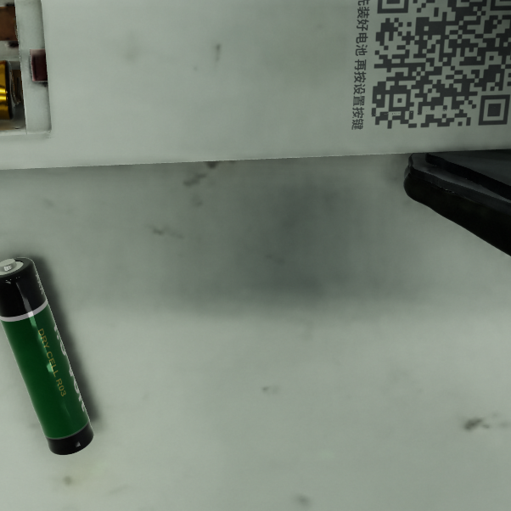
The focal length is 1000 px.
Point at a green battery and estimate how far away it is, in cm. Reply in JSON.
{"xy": [19, 327], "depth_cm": 19.8}
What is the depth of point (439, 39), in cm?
17.2
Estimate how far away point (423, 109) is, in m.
0.18
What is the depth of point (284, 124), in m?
0.17
